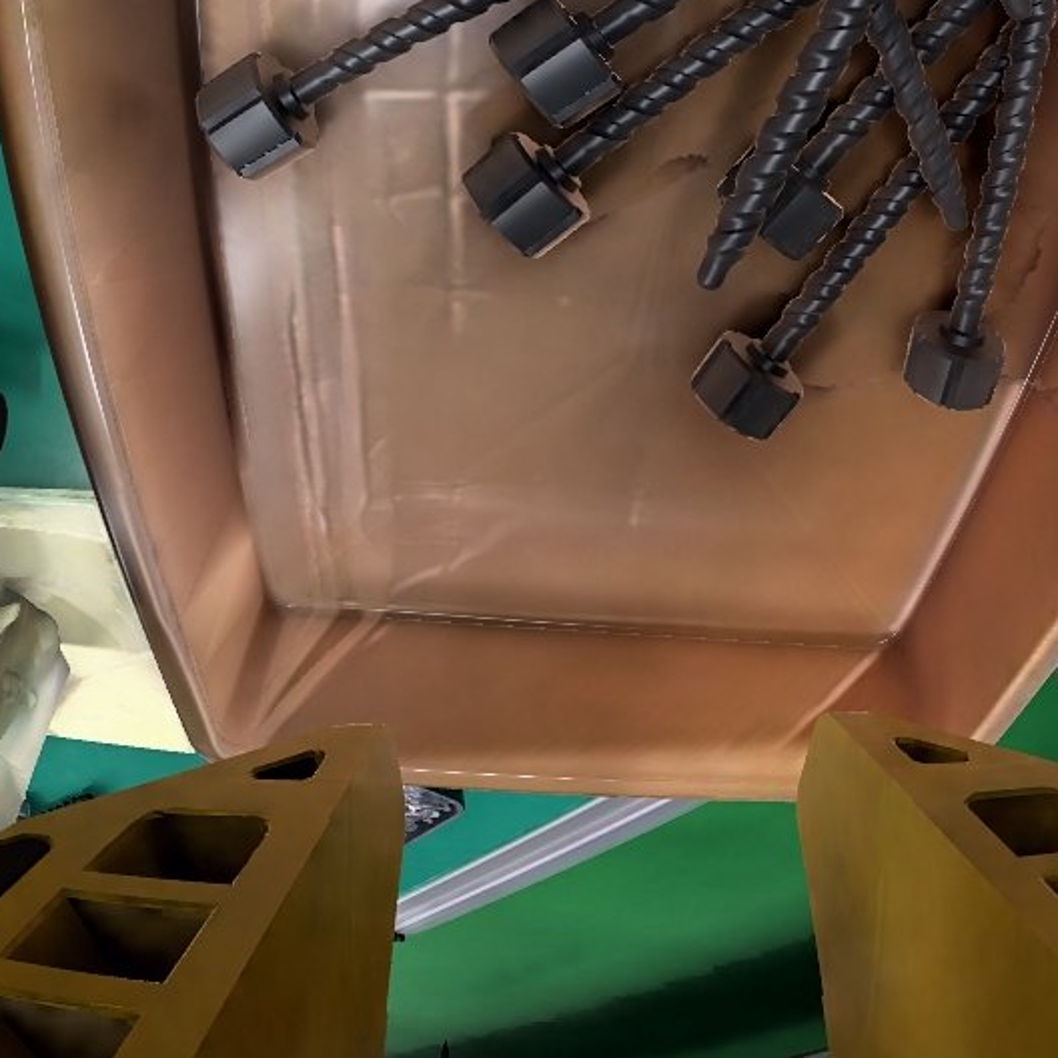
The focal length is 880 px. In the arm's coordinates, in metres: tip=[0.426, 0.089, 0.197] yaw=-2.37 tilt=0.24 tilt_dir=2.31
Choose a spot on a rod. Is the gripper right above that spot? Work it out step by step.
Rod: at (726, 239)
Going straight down, the gripper lands at: (583, 220)
Gap right in the picture ≈ 0.027 m
Gap up in the picture ≈ 0.007 m (as if seen from straight overhead; perspective puts the point's pixel below the landing spot)
Picture right, in the arm's axes = (cos(yaw), sin(yaw)) = (cos(-2.37), sin(-2.37)) = (-0.717, -0.697)
Picture up, in the arm's axes = (-sin(yaw), cos(yaw)) = (0.697, -0.717)
Move = gap right × picture right + gap up × picture up = 0.027 × (-0.717, -0.697) + 0.007 × (0.697, -0.717) = (-0.014, -0.024) m
New position = tip + move = (0.426, 0.089) + (-0.014, -0.024) = (0.412, 0.065) m
Distance to move = √((-0.014)² + (-0.024)²) = 0.028 m
Lined up (within 0.02 m)? 0.028 ≥ 0.02, so no
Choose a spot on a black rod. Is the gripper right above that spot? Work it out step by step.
Black rod: at (267, 101)
Going straight down, the gripper lands at: (583, 220)
Gap right in the picture ≈ -0.063 m
Gap up in the picture ≈ 0.031 m
Picture right, in the arm's axes = (cos(yaw), sin(yaw)) = (cos(-2.37), sin(-2.37)) = (-0.717, -0.697)
Picture up, in the arm's axes = (-sin(yaw), cos(yaw)) = (0.697, -0.717)
Move = gap right × picture right + gap up × picture up = -0.063 × (-0.717, -0.697) + 0.031 × (0.697, -0.717) = (0.067, 0.022) m
New position = tip + move = (0.426, 0.089) + (0.067, 0.022) = (0.493, 0.111) m
Distance to move = √(0.067² + 0.022²) = 0.071 m
Lined up (within 0.02 m)? 0.071 ≥ 0.02, so no
